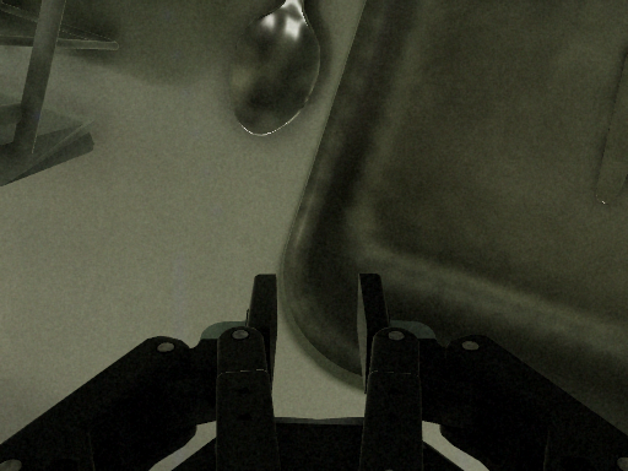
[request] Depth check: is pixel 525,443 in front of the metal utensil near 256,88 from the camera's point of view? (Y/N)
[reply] Y
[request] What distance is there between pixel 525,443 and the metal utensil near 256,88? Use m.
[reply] 0.183 m
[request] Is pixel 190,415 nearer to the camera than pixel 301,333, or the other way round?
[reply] Pixel 190,415
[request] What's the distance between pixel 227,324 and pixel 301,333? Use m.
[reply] 0.139 m
